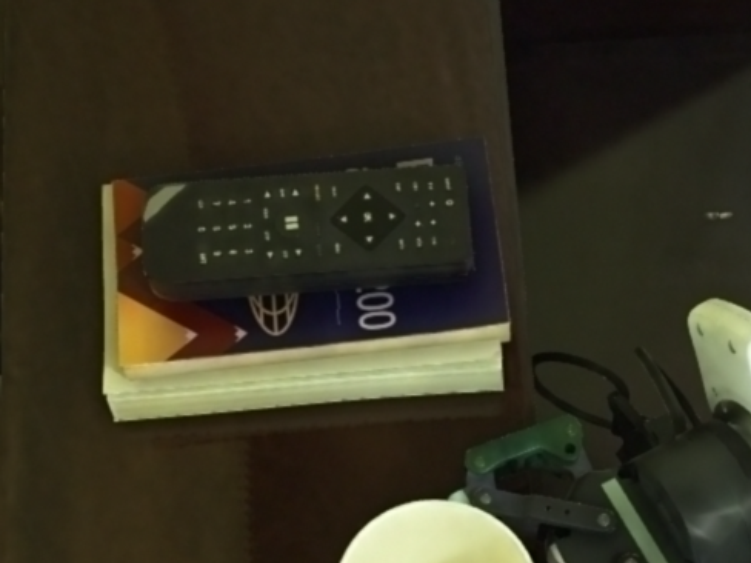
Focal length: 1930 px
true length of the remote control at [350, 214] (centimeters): 15.9
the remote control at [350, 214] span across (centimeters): 5.9
